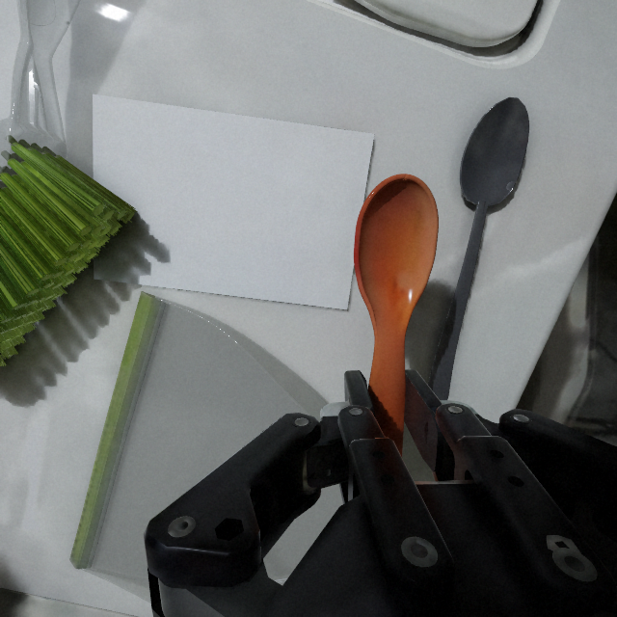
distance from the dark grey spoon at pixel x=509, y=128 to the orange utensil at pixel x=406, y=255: 106 mm
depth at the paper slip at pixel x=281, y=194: 202 mm
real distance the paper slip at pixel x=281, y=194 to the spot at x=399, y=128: 73 mm
